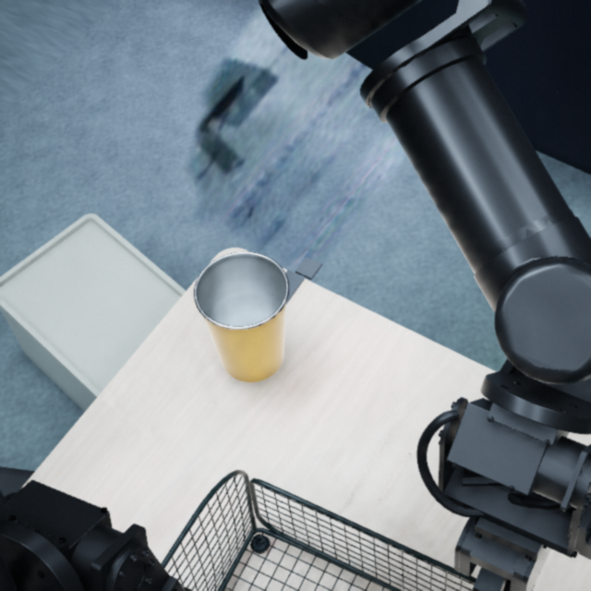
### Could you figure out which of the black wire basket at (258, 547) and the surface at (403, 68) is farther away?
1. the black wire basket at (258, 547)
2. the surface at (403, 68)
1. the black wire basket at (258, 547)

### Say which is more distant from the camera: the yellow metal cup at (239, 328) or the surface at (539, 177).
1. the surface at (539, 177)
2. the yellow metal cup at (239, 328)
2. the yellow metal cup at (239, 328)

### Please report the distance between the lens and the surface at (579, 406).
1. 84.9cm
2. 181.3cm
1. 84.9cm

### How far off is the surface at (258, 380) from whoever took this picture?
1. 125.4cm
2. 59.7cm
1. 125.4cm

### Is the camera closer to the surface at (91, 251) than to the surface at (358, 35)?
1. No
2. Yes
1. No

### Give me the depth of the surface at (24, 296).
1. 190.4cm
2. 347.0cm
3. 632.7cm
1. 190.4cm

